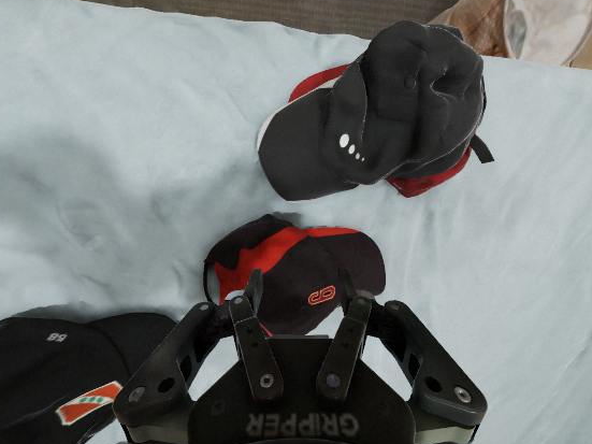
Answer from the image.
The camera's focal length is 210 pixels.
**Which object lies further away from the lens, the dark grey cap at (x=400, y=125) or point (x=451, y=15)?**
point (x=451, y=15)

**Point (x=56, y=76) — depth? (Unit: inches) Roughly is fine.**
9

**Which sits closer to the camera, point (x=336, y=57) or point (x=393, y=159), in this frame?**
point (x=393, y=159)

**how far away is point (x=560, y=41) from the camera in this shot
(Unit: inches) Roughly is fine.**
30

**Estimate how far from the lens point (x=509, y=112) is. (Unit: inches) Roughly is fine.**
12

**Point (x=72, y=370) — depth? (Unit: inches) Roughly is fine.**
10

